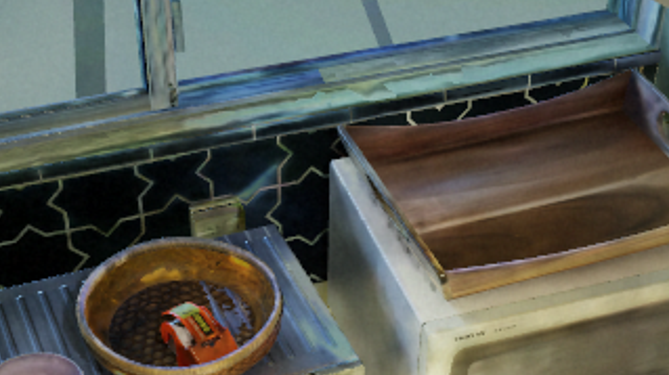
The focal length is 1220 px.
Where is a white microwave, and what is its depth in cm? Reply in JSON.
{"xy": [657, 340], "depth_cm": 168.0}
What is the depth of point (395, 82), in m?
1.90
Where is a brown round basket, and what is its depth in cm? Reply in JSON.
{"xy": [135, 298], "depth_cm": 159.2}
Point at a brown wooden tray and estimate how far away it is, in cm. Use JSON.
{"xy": [579, 206], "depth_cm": 171.4}
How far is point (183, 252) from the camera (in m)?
1.62
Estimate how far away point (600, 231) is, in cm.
167.3
